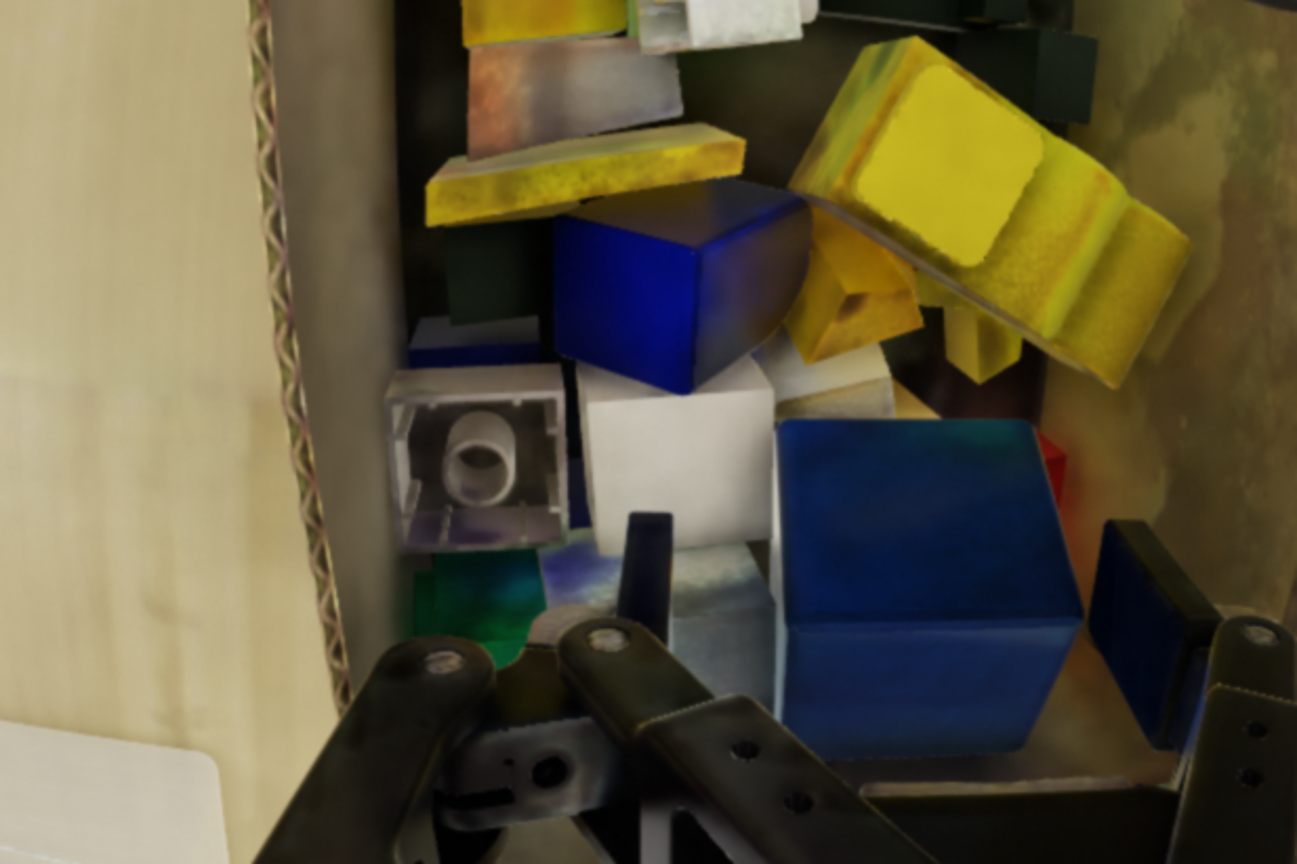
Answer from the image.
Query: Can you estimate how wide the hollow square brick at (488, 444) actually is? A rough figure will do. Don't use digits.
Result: Three centimetres
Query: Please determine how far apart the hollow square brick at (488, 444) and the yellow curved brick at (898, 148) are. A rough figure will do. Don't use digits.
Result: Nine centimetres
